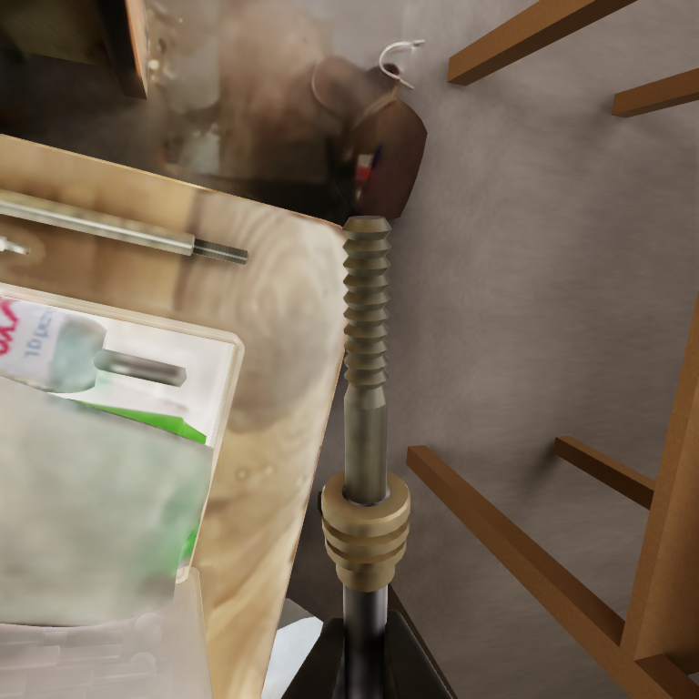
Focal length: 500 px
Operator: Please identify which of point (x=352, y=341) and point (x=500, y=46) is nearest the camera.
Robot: point (x=352, y=341)
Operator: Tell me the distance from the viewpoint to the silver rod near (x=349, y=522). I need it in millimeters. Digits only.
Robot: 77
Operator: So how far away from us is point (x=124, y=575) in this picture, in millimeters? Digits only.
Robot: 170
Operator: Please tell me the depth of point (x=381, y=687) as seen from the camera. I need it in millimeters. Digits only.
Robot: 96
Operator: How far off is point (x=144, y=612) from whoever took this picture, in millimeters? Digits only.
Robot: 178
